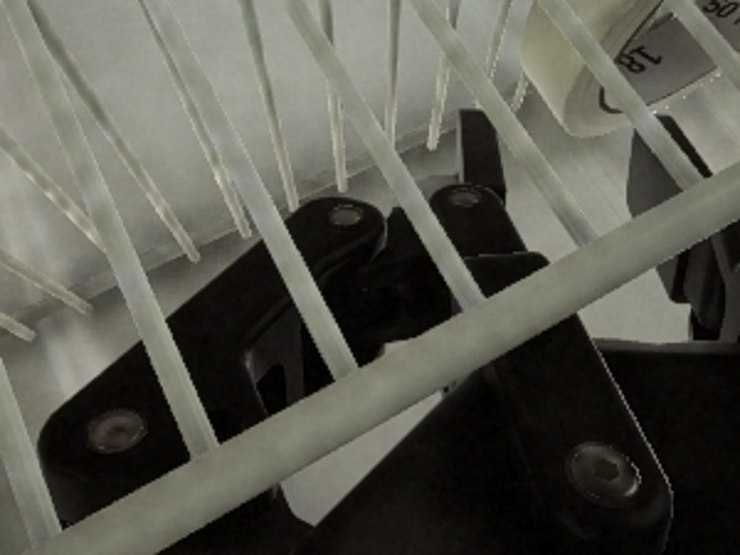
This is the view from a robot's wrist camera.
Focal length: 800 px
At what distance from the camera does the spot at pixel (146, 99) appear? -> About 21.5 centimeters
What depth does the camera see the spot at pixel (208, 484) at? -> About 6.4 centimeters
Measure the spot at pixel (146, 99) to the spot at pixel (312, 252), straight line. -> About 12.5 centimeters
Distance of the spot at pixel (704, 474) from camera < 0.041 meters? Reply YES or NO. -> NO
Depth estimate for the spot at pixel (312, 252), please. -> About 11.1 centimeters
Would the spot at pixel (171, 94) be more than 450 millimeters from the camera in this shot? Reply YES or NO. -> NO
